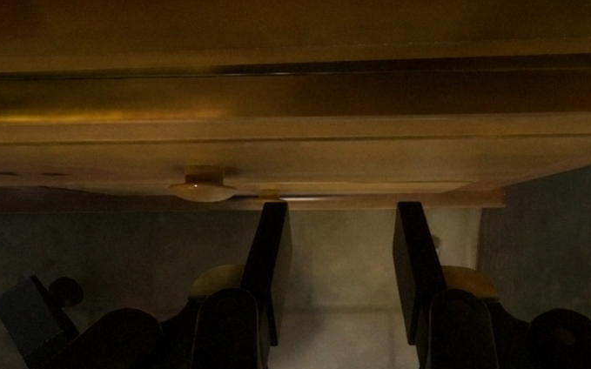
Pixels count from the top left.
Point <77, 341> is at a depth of seventy-five millimetres.
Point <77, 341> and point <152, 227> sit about seven hundred forty millimetres from each other.
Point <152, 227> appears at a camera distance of seven hundred seventy-five millimetres.
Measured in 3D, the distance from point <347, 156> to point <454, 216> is five hundred fifty-three millimetres.
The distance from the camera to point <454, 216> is six hundred ninety-eight millimetres.
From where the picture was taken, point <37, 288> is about six hundred fifty-six millimetres away.
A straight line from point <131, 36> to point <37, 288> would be six hundred ninety-two millimetres long.
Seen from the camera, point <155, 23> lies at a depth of one hundred millimetres.
